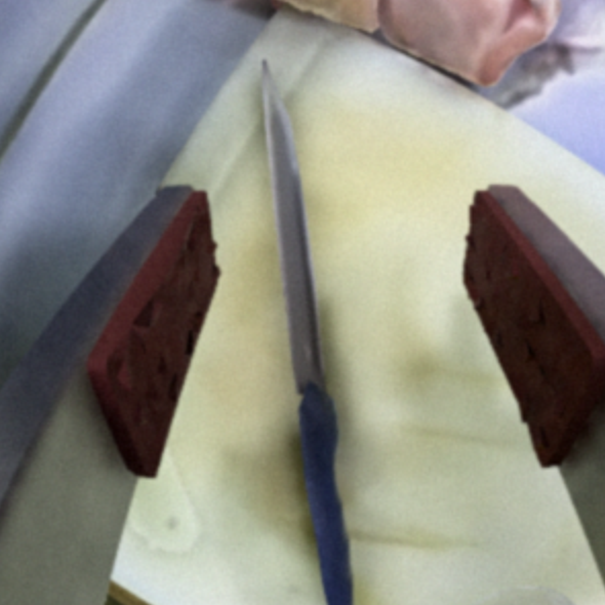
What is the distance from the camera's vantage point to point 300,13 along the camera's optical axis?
15.3 cm

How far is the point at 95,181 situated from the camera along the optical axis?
18.1 cm

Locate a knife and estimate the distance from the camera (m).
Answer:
(335, 558), 0.150 m

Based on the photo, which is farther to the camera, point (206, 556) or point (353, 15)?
point (206, 556)

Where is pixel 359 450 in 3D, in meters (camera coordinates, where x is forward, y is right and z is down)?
(0.163, 0.020, 0.053)

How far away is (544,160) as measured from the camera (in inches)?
5.77

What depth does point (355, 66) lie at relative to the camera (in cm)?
15.2

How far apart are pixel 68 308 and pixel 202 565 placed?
174 mm

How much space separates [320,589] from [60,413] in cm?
17.8

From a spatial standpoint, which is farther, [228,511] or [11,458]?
[228,511]

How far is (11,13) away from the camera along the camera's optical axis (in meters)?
0.137

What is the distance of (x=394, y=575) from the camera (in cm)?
16.6

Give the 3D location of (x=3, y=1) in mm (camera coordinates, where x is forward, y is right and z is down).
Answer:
(129, -120, -109)

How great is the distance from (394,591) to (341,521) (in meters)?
0.050

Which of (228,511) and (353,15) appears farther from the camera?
(228,511)

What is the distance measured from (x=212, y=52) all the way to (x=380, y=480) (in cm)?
17.9

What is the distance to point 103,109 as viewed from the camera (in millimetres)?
178

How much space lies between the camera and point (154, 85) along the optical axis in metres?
0.174
